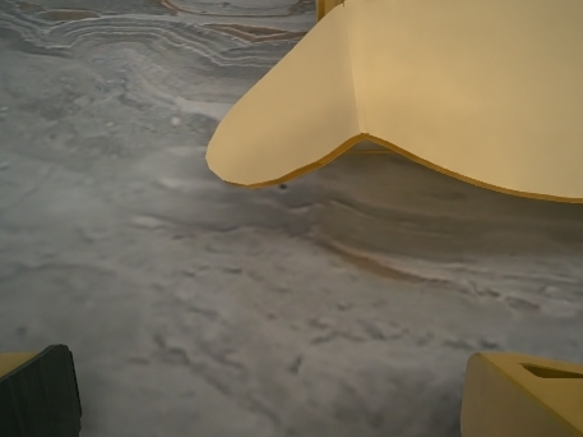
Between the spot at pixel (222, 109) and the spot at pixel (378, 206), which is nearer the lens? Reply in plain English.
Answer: Between the spot at pixel (378, 206) and the spot at pixel (222, 109), the one closer to the camera is the spot at pixel (378, 206).
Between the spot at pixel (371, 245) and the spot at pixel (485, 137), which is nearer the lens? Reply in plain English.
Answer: Between the spot at pixel (485, 137) and the spot at pixel (371, 245), the one closer to the camera is the spot at pixel (485, 137).
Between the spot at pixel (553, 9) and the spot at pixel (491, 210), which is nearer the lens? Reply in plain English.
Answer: Between the spot at pixel (491, 210) and the spot at pixel (553, 9), the one closer to the camera is the spot at pixel (553, 9).
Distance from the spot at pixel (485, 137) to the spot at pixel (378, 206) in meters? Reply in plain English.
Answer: Measured in 3D, the distance from the spot at pixel (378, 206) to the spot at pixel (485, 137) is 0.043 metres.
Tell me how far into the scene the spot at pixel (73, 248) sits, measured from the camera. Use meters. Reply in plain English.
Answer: The spot at pixel (73, 248) has a depth from the camera of 0.125 metres.
